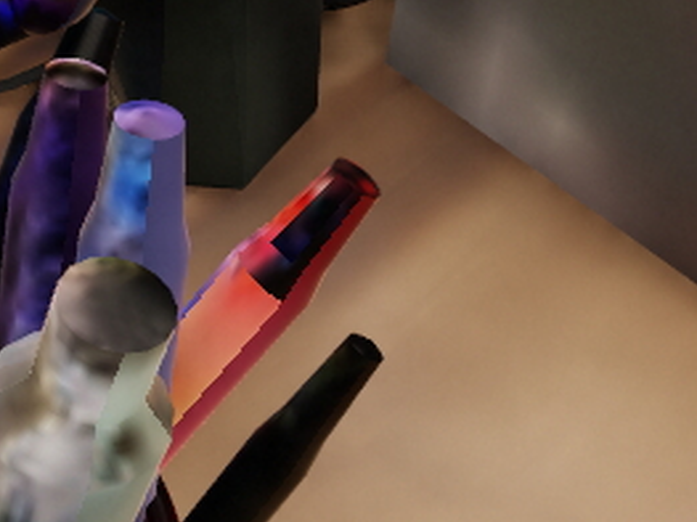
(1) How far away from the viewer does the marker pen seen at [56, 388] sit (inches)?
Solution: Around 5.8 inches.
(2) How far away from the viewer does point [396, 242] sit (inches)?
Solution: Around 14.5 inches.
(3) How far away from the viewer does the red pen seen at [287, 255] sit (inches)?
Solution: Around 7.3 inches.
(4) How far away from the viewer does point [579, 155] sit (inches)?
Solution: Around 14.9 inches.
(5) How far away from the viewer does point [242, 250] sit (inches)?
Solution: Around 7.4 inches.
